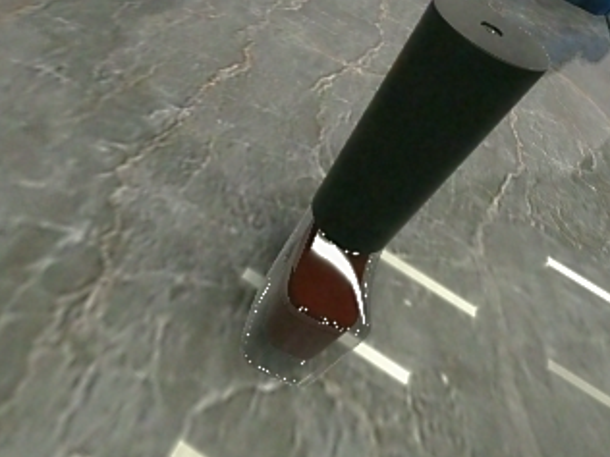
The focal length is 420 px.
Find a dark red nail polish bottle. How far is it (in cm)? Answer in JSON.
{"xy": [336, 292], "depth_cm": 6.4}
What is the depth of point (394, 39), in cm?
19.7
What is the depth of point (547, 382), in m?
0.10
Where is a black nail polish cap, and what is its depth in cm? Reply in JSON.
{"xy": [427, 112], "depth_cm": 4.9}
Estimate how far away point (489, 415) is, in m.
0.09
